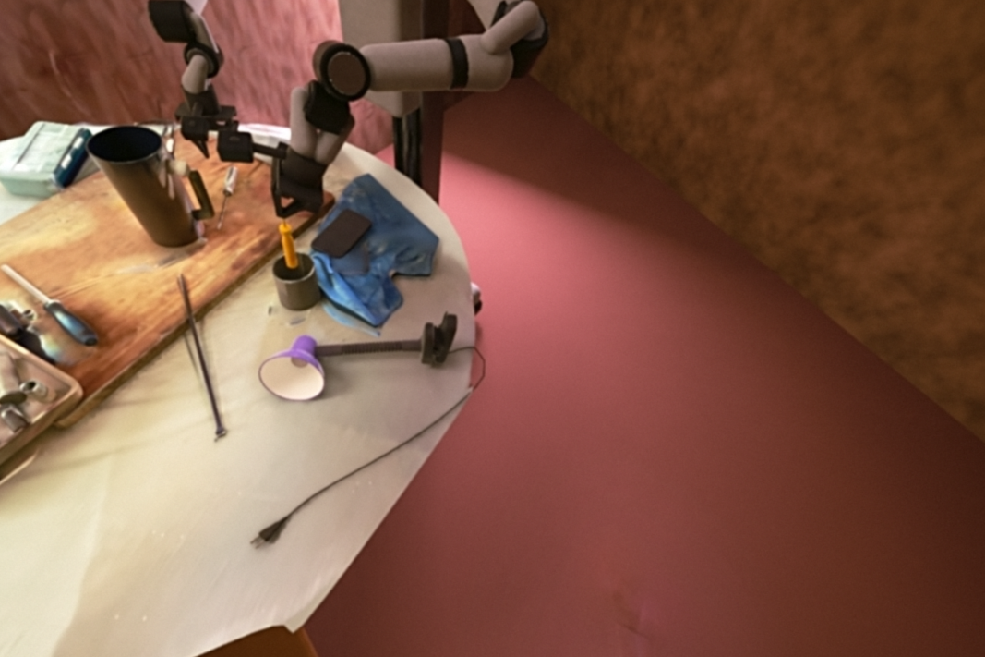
Now determine: the purple desk lamp seen at (284,369) or the black phone, which is farther from the camera?
black phone
check: width of the metallic mug < 25 centimeters?
Yes
Estimate the camera's range to the metallic mug. Report lengths in cm. Digits only.
85.5
How far into the scene is the tin can, counting from the camera (cm)? Digits only.
85.8
